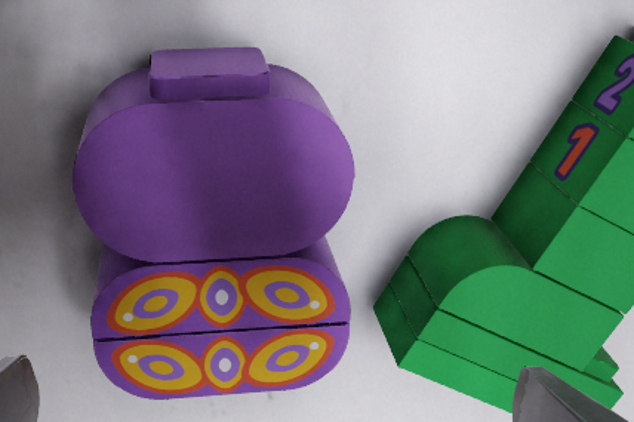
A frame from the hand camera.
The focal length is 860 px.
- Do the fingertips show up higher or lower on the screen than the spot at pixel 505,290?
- Lower.
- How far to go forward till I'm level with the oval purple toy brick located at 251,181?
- 0.060 meters.
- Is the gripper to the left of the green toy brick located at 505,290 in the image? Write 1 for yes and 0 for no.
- 1
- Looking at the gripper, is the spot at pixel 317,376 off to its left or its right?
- Right.
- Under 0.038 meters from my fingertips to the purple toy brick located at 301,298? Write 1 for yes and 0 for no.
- 0
